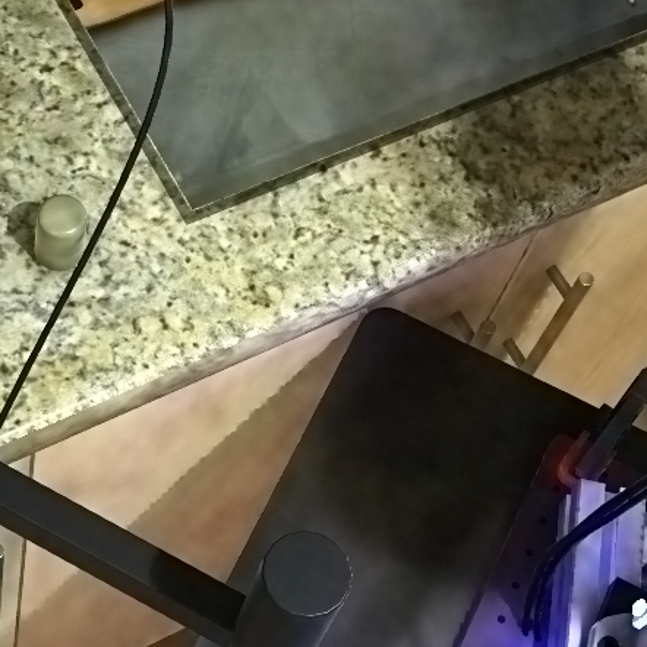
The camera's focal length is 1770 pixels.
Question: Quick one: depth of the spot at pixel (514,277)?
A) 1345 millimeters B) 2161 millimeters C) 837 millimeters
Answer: A

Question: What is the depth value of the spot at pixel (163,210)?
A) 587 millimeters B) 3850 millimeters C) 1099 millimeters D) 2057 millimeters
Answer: C

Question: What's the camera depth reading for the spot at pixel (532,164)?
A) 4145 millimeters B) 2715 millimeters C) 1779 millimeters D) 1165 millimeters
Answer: D

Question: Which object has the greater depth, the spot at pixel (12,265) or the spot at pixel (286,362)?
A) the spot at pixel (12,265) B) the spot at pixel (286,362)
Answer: B

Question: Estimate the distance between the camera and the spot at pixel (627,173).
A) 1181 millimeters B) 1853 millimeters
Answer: A

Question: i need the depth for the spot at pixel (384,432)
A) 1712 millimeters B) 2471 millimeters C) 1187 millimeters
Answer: C

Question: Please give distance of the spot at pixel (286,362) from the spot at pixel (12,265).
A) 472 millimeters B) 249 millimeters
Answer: B

